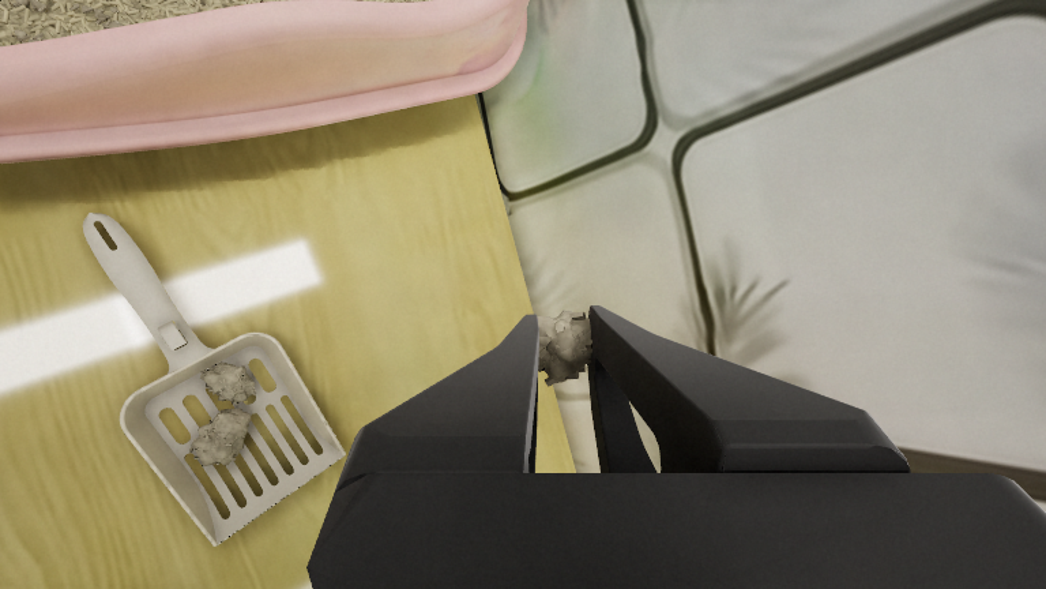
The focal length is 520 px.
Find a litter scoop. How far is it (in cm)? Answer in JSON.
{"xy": [127, 254], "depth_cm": 32.7}
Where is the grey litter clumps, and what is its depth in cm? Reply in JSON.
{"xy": [225, 435], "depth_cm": 34.8}
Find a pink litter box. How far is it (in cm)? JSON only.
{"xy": [402, 49], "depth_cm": 30.4}
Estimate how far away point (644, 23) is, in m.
0.332
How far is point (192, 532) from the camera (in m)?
0.357
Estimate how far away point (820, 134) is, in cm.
26.3
